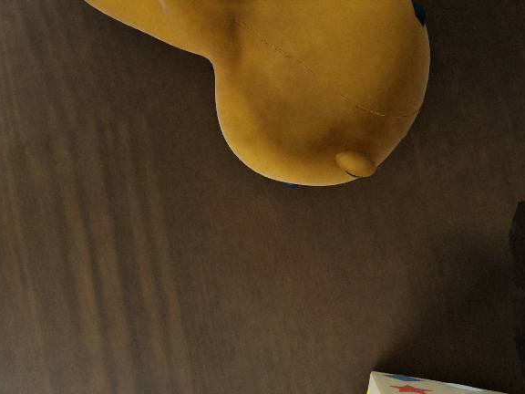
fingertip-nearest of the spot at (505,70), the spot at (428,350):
the spot at (428,350)
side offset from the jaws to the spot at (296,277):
right 1.9 cm
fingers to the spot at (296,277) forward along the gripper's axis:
8.4 cm
